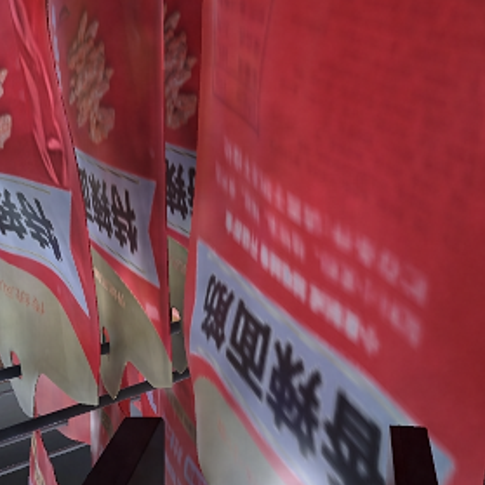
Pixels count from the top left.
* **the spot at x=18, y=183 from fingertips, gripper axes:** 123 mm left, then 21 mm up, then 199 mm forward.
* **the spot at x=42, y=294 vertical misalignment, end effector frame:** 31 mm down.
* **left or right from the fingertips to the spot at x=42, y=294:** Left.
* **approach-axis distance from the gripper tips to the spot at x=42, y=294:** 215 mm.
